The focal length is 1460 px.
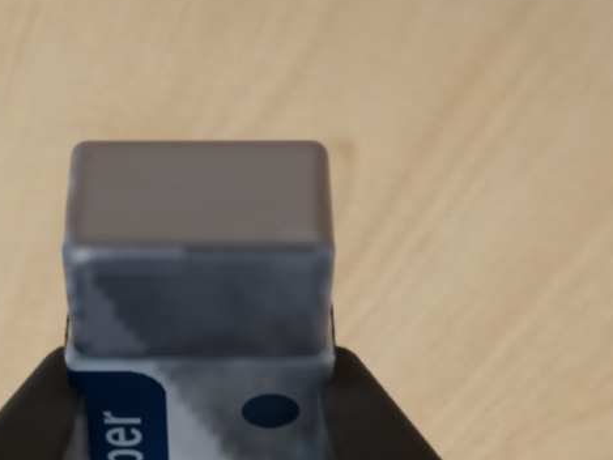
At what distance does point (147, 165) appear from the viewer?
92mm

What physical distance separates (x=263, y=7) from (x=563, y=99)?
35 millimetres

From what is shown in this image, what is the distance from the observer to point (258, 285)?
0.295 ft

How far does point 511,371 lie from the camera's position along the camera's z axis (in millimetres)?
199

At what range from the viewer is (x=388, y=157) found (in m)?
0.171

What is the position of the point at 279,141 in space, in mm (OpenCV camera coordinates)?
(-2, -6, 94)

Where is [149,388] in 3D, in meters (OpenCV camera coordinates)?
(-0.010, 0.011, 0.097)

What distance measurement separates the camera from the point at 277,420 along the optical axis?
100mm

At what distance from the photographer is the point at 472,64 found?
16.0 centimetres

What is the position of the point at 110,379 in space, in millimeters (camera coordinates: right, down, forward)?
(-13, 10, 96)

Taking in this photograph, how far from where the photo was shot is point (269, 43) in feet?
0.525

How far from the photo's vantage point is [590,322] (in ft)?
0.624

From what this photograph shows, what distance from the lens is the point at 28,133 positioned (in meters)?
0.173
